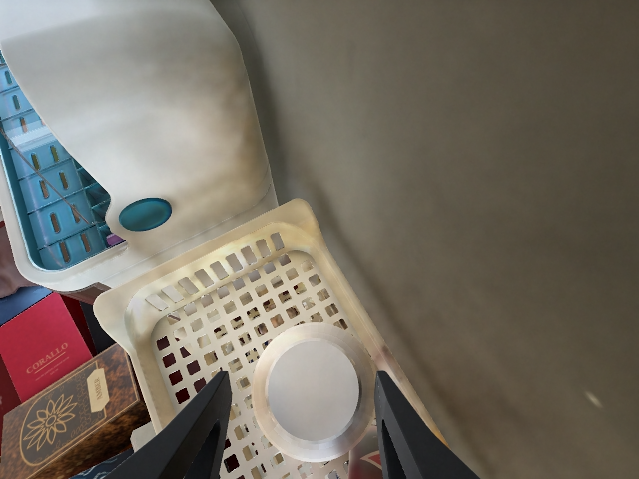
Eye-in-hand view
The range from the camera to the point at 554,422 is 12.7 centimetres.
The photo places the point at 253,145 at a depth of 29.2 centimetres.
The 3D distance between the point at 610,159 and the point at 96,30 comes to 23.7 centimetres.
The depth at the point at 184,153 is 24.9 centimetres.
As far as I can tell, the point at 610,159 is 6.7 centimetres from the camera.
